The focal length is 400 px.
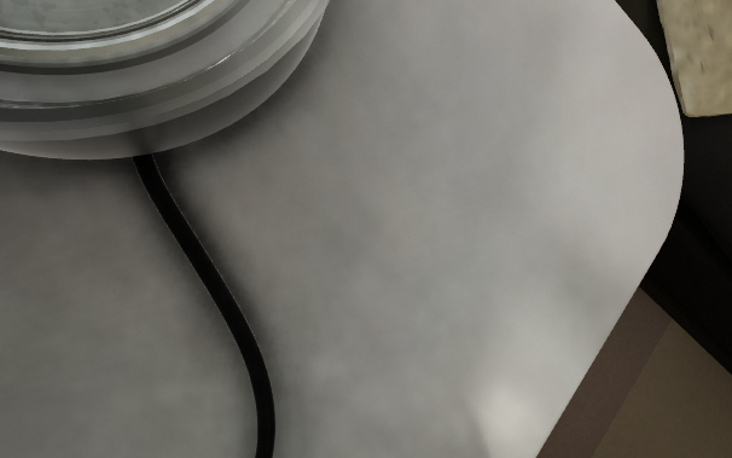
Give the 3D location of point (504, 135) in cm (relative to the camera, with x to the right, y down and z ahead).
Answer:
(6.2, -4.1, 18.0)

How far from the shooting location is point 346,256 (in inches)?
6.27

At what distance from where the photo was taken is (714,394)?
1.211 metres

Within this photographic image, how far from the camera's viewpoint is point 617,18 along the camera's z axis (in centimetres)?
19.8

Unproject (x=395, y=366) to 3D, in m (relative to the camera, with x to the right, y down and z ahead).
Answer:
(0.012, 0.056, 0.164)

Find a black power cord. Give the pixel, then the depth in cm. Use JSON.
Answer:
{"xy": [259, 367], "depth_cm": 13.2}

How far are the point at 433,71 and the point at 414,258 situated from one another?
7.9 cm

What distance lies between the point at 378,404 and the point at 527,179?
0.117m

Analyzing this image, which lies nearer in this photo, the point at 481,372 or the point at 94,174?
the point at 94,174

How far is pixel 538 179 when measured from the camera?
0.603 ft

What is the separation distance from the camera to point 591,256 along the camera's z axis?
0.191 m

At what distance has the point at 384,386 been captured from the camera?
162 millimetres

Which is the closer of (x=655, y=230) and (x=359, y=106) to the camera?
(x=359, y=106)

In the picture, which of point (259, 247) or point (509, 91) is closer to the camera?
point (259, 247)

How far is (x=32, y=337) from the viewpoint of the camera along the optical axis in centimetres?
13.1

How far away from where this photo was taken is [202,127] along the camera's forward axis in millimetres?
116

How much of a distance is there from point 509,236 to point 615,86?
95 millimetres

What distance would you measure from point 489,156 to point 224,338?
13.1cm
